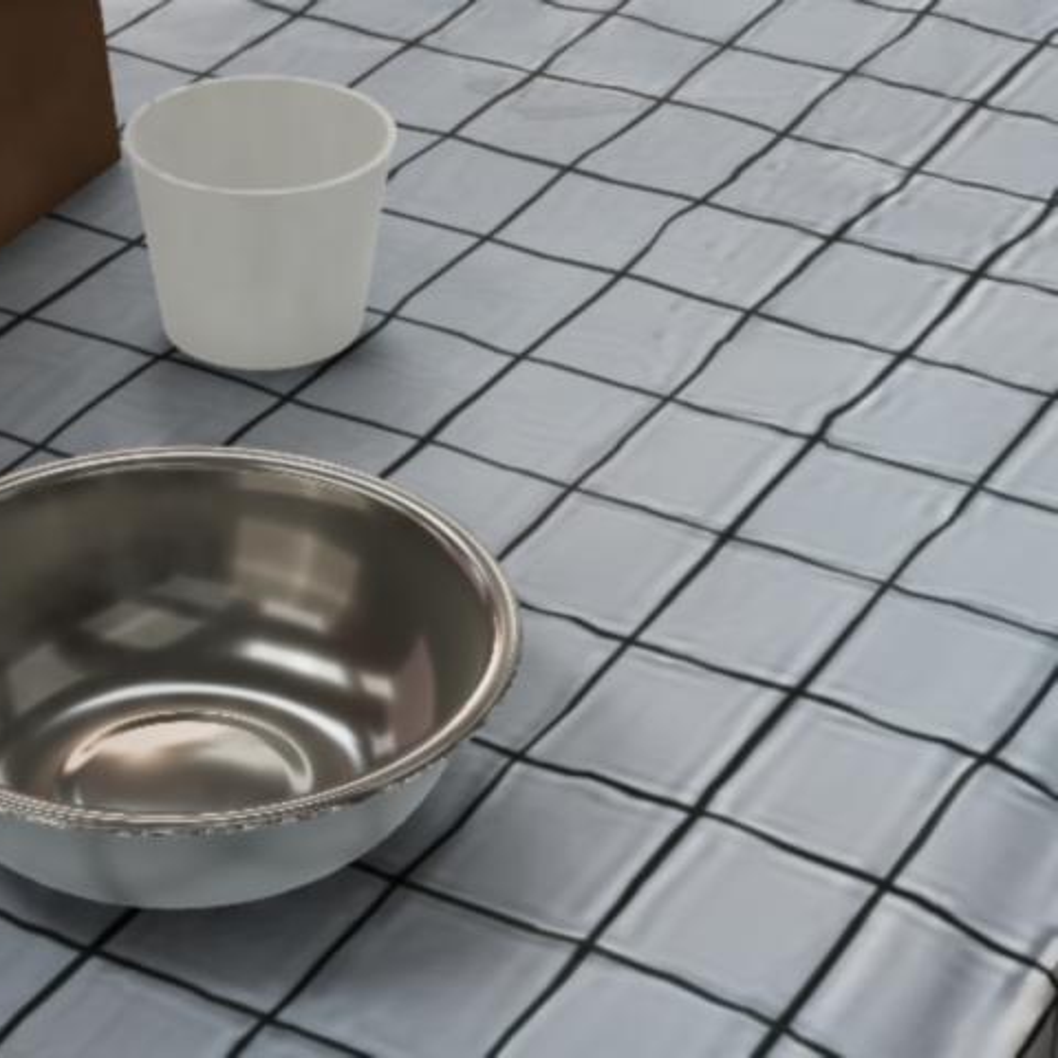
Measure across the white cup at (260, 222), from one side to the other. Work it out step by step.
Real size ≈ 5.5 cm
Opposite edges: (143, 222), (378, 222)
Apparent size = 378 − 143 = 235 px
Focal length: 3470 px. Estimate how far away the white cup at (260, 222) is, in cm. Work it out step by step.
Distance = focal length × real size / apparent size = 3470 × 5.5 / 235 = 81.2 cm
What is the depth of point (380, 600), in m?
0.700
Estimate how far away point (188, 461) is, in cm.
70.8
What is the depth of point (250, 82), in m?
0.838
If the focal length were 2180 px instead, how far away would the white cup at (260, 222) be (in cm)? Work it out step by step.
Distance = focal length × real size / apparent size = 2180 × 5.5 / 235 = 51.0 cm
